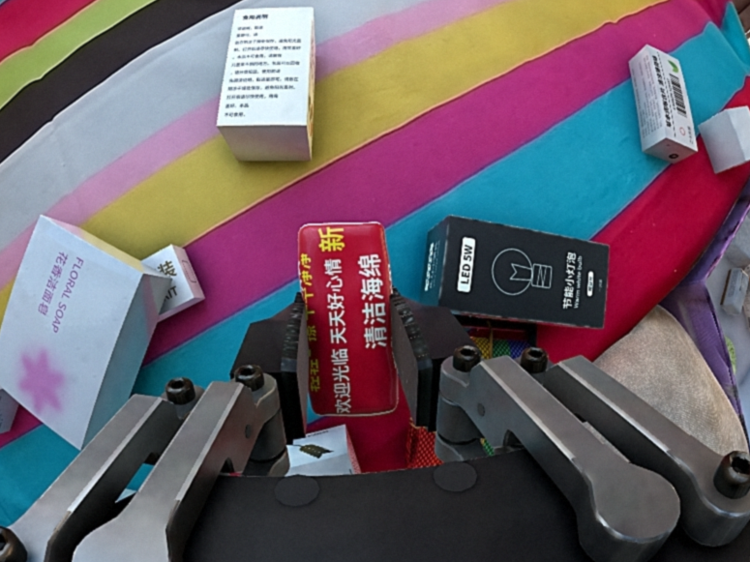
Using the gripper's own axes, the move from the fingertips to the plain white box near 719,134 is 0.28 metres to the right, 0.09 metres up and 0.06 metres forward.
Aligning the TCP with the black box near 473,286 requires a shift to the right.
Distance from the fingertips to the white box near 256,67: 0.11 metres.
